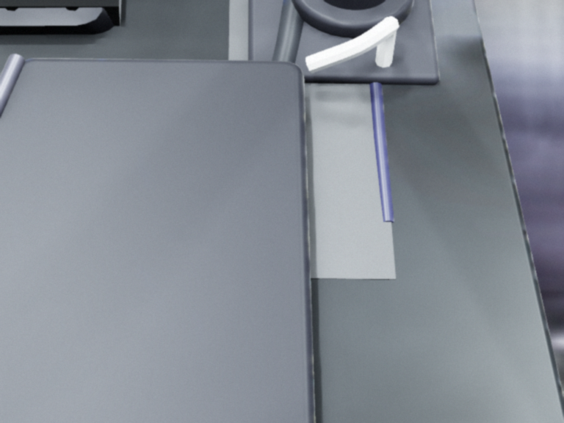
Prompt: How far into the scene is the spot at x=262, y=187, counting from the camera?
Response: roughly 58.8 cm

Prompt: Say whether the spot at x=150, y=131 is located less than 100 cm from the camera that shot this. True or false?
Response: true

Prompt: Tell me which of the spot at x=445, y=394 and the spot at x=429, y=62 is more distant from the lens.
Response: the spot at x=429, y=62

Prompt: Estimate the camera's range to the spot at x=0, y=349.
Response: roughly 53.3 cm

Prompt: The spot at x=262, y=187 to the spot at x=503, y=392, how far?
Response: roughly 11.7 cm

Prompt: If I'm looking through this camera, how far away is the spot at x=503, y=392?
Response: roughly 55.0 cm

